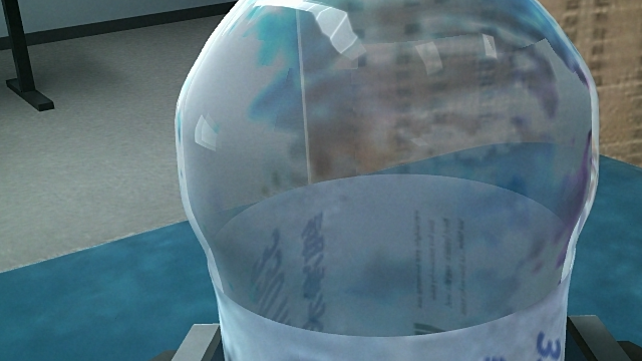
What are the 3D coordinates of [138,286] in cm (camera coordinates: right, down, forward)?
(-8.2, 4.8, 36.6)

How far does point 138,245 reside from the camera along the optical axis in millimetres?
408

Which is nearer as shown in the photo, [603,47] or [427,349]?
[427,349]

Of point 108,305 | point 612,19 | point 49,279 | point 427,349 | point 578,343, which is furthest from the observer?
point 612,19

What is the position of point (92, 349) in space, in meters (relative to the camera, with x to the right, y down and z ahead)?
(-0.090, 0.066, 0.319)

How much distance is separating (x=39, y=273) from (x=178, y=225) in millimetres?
75

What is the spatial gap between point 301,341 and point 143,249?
0.309m

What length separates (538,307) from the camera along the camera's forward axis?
0.108 metres

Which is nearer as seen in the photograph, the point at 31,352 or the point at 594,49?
the point at 31,352

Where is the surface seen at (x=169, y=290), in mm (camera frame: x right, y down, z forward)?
(-68, 49, 361)

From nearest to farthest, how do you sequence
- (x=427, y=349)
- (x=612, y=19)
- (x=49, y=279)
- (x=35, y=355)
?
(x=427, y=349) < (x=35, y=355) < (x=49, y=279) < (x=612, y=19)

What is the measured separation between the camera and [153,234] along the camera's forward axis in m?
0.419

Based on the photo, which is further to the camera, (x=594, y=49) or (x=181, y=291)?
(x=594, y=49)

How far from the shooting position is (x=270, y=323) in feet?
0.354

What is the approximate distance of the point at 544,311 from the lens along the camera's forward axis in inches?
4.33

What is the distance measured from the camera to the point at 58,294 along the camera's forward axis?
36.4 centimetres

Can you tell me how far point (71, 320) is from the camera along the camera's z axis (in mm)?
342

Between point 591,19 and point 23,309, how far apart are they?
17.25 inches

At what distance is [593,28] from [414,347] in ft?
1.774

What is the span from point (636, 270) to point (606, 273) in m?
0.013

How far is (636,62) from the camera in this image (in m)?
0.608

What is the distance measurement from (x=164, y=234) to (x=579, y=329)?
30.6 centimetres

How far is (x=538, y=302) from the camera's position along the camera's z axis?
108 millimetres
